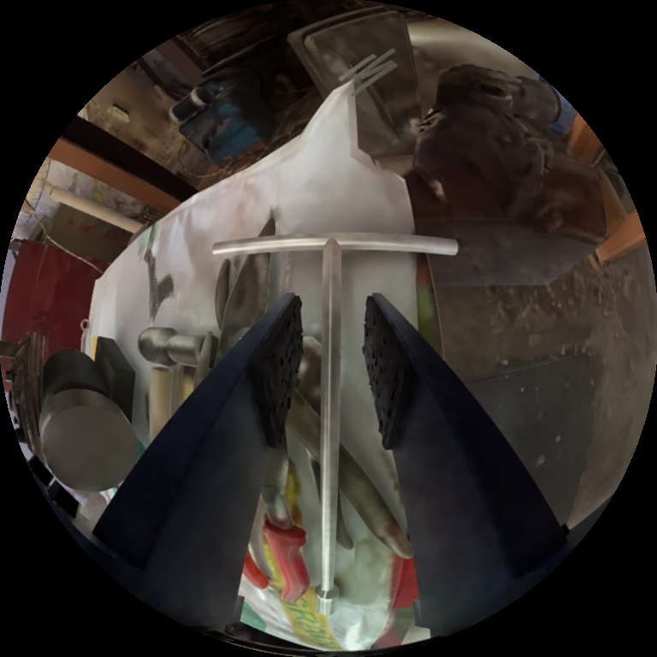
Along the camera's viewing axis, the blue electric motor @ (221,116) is two hundred twenty-two millimetres out.
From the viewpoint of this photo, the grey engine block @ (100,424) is one hundred fourteen millimetres away.
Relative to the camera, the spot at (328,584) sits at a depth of seventy-eight millimetres.
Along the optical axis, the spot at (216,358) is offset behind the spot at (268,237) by twenty-six millimetres.
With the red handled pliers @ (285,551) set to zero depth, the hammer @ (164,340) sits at fifty-one millimetres.
